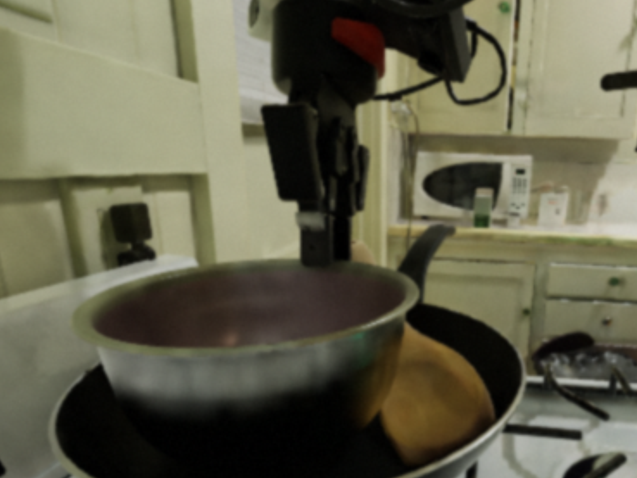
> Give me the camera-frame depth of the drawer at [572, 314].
approximately 1416 mm
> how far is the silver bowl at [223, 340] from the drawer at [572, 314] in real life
approximately 1445 mm
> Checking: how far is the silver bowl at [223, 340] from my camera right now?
approximately 350 mm
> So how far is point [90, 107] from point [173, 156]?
approximately 101 mm
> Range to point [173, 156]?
approximately 535 mm
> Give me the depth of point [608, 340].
approximately 1401 mm
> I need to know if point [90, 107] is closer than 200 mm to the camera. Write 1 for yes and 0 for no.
0
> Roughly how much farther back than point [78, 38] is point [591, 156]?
approximately 1338 mm
